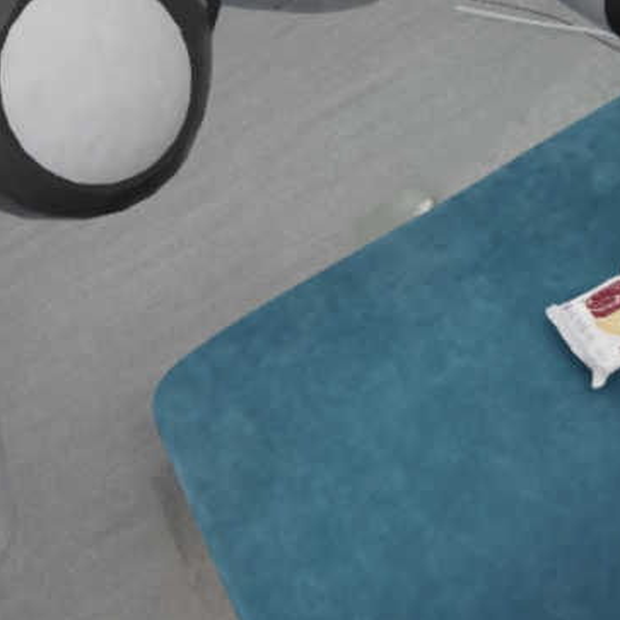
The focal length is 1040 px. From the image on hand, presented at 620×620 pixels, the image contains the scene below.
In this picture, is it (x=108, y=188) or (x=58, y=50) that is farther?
(x=108, y=188)

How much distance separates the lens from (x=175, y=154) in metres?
0.365

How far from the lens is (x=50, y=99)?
1.073ft

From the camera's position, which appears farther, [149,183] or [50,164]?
[149,183]

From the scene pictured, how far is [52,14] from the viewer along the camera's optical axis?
324 mm

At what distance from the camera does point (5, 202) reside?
352 mm

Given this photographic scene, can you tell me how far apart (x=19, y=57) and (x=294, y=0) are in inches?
6.95

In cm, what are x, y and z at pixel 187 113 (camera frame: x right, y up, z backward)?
(-4.3, 6.8, -36.3)

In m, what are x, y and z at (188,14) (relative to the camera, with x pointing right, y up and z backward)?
(-0.041, 0.100, -0.357)

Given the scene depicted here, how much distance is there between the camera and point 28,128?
33.0 centimetres

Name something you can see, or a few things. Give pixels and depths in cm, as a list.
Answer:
- white wrapped snack [617,304]: 88.2 cm

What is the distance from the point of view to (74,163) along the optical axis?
340 mm

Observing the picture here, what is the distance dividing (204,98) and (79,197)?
0.194 ft

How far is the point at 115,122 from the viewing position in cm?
33.9

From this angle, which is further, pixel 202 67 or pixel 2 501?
pixel 2 501

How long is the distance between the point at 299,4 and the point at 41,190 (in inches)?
7.18

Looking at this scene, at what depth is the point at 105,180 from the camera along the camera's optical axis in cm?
35.1

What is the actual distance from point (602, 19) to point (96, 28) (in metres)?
0.373
